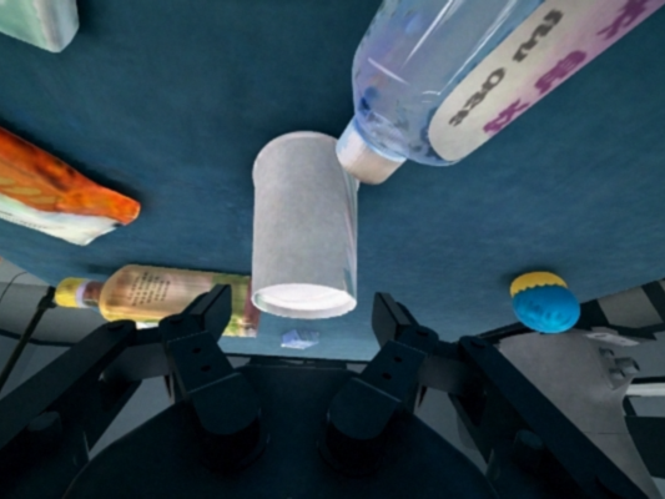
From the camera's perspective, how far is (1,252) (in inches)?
9.73

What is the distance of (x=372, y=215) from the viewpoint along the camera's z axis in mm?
205

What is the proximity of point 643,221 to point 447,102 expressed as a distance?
242 mm

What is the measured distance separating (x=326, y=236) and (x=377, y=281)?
0.204 m

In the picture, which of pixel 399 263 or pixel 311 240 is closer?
pixel 311 240

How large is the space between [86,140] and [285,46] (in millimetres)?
127

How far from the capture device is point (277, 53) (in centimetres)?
10.9

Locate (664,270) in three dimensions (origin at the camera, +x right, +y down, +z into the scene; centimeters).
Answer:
(33.0, 2.0, 28.9)

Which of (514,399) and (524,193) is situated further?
(524,193)

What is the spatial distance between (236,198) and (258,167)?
0.045 m

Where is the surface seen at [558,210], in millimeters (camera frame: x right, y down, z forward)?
(162, -29, 203)

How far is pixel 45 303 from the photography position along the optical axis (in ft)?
2.314

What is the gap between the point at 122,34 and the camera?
0.101 meters

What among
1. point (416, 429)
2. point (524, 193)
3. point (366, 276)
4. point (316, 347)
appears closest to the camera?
point (416, 429)

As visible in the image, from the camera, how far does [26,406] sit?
56 mm

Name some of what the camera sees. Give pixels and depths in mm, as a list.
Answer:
- yellow toy eggshell (532,282): 279 mm

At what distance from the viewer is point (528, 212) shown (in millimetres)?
205

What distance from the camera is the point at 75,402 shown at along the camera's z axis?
6.5cm
